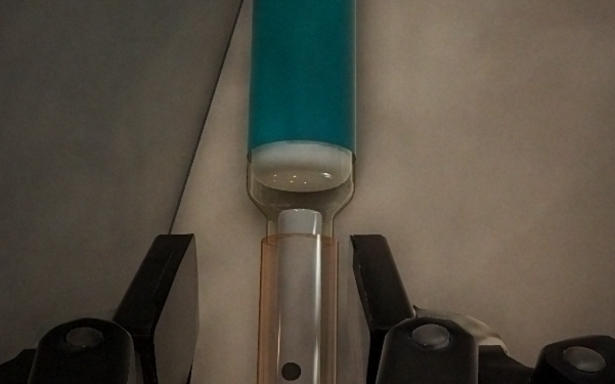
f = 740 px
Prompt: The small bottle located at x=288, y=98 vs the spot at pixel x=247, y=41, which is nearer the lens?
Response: The small bottle located at x=288, y=98.

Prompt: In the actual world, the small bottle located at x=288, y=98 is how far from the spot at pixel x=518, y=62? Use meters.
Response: Around 0.052 m.

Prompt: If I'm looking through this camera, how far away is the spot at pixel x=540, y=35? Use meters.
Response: Around 0.162 m.

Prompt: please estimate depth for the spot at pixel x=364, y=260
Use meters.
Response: Around 0.125 m.

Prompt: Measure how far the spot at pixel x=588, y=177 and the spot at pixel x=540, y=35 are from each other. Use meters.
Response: Around 0.034 m.

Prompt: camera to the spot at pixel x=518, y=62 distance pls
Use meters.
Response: Around 0.162 m.

